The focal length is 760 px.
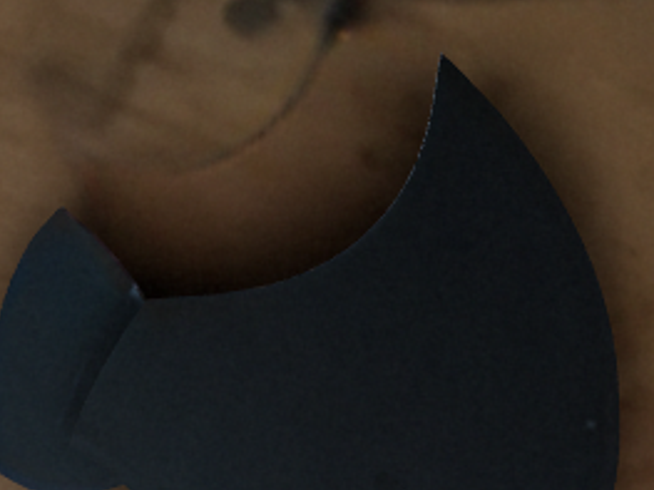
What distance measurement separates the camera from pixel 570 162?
0.363ft

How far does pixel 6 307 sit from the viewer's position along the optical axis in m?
0.121

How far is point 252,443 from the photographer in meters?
0.114

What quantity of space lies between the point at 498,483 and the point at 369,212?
0.047m

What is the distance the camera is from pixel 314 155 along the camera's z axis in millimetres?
116

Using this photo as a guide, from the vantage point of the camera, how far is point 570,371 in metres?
0.110

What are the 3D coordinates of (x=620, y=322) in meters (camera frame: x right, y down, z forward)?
(0.046, 0.012, 0.112)

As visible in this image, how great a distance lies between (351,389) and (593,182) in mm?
48

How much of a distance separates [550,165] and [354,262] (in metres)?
0.033

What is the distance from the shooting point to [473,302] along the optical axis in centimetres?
11.0

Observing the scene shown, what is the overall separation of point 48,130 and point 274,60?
4.0cm

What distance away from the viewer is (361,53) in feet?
0.372

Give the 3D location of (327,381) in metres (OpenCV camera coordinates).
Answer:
(0.000, 0.020, 0.112)

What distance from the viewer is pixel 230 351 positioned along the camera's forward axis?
0.367 ft

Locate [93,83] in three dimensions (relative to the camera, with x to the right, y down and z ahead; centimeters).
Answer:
(-3.8, -2.7, 12.0)

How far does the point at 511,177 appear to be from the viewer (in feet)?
0.353
